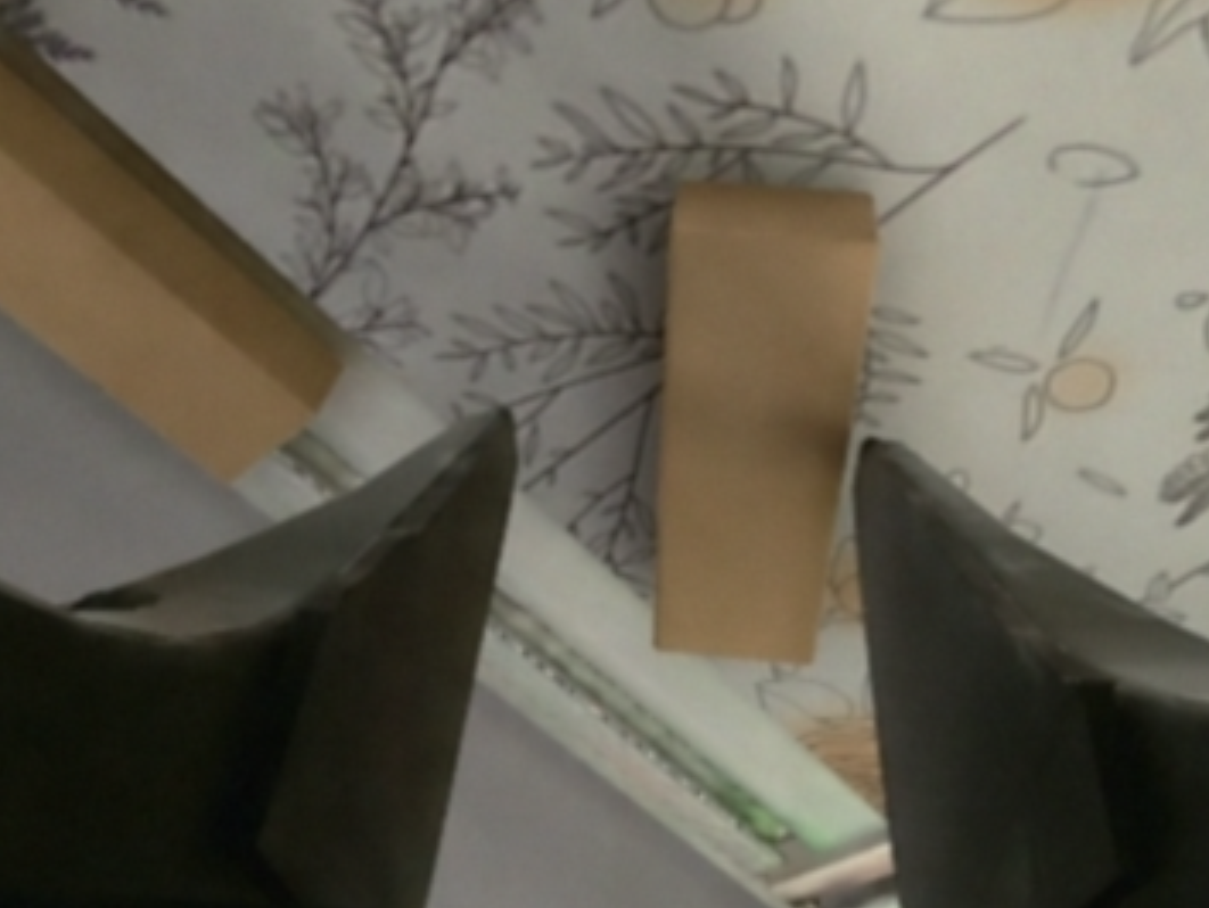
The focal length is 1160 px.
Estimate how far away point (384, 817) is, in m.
0.10
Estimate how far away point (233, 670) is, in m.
0.07
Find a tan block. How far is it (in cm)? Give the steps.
Location: (746, 315)
Edges: (663, 416), (849, 429)
Size in pixels = sqrt((849 - 663)^2 + (429 - 416)^2) = 186 px
Physical size: about 2.5 cm
Depth = focal length * physical size / size in pixels = 1160 * 2.5 / 186 = 15.6 cm
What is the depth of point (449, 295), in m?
0.17
